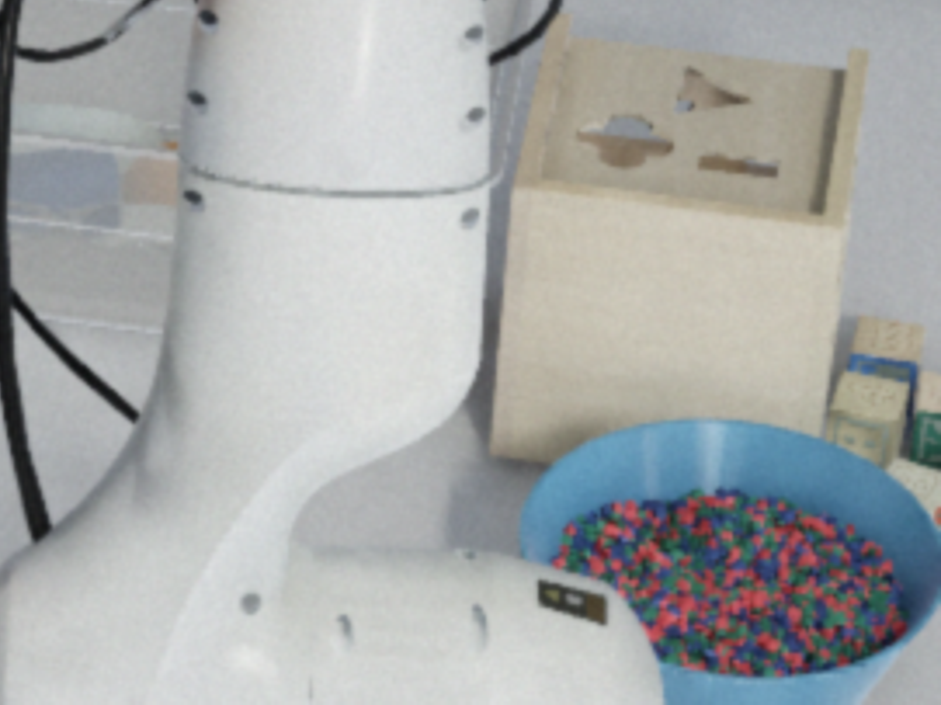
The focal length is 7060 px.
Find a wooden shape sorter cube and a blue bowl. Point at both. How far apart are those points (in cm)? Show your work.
Wooden shape sorter cube: at (595, 286), depth ≈ 301.0 cm
Blue bowl: at (581, 480), depth ≈ 296.5 cm
Gap across the image ≈ 8.1 cm
Depth gap = 301.0 − 296.5 = 4.5 cm
Total distance = √(gap across the image² + depth gap²) = √(8.1² + 4.5²) = 9.3 cm
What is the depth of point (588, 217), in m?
2.991
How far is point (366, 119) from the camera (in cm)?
245.0
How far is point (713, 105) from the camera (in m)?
3.104
